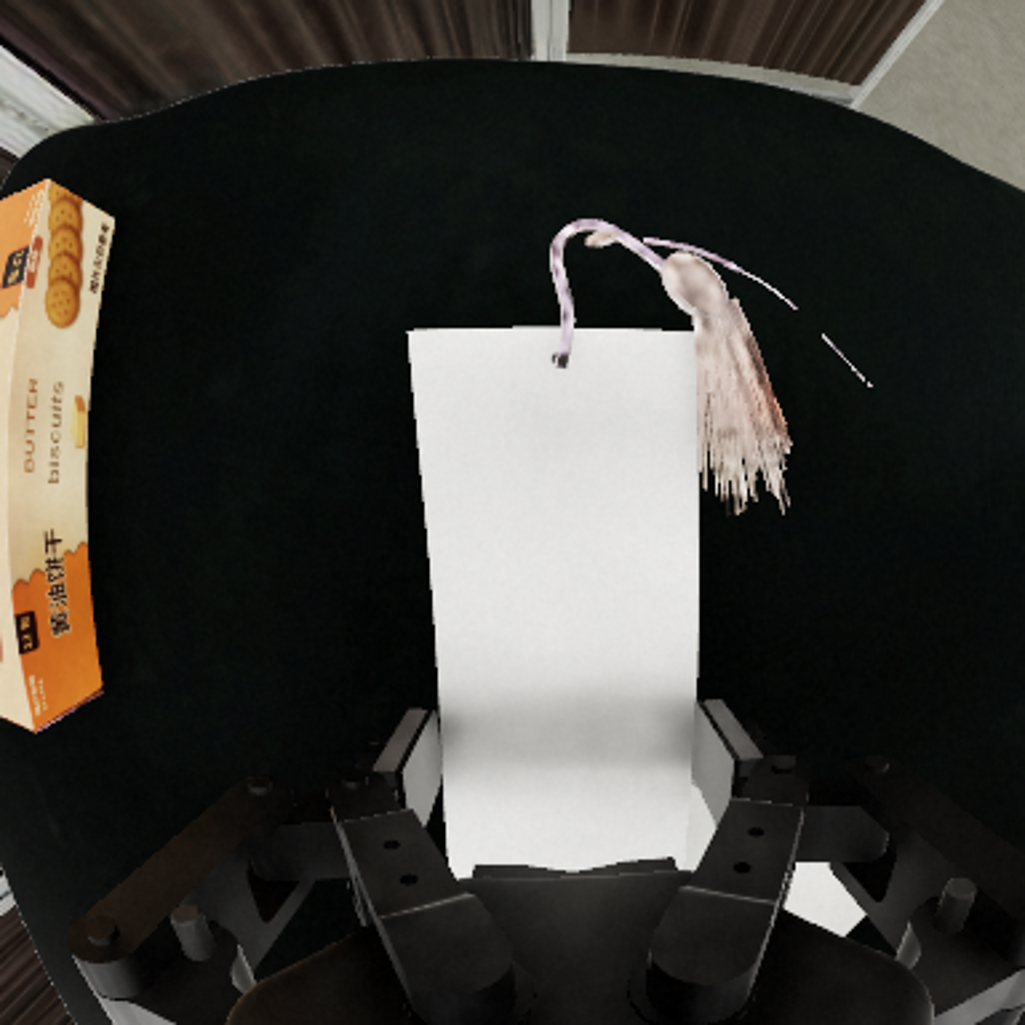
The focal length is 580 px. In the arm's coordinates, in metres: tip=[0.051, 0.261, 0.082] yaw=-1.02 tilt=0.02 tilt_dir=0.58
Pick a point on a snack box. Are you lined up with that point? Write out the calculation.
Snack box: at (36, 276)
Where the gripper would land: (563, 672)
Offset right in the picture: about -0.206 m
Offset up in the picture: about 0.160 m
Picture right, in the arm's axes = (cos(yaw), sin(yaw)) = (cos(-1.02), sin(-1.02)) = (0.523, -0.852)
Picture up, in the arm's axes = (-sin(yaw), cos(yaw)) = (0.852, 0.523)
Move = offset right * picture right + offset up * picture up = -0.206 * (0.523, -0.852) + 0.160 * (0.852, 0.523) = (0.029, 0.259) m
Goal = tip + move = (0.051, 0.261) + (0.029, 0.259) = (0.080, 0.520) m
Length of the move = sqrt(0.029^2 + 0.259^2) = 0.261 m
Lined up (within 0.02 m)? 0.261 >= 0.02, so no
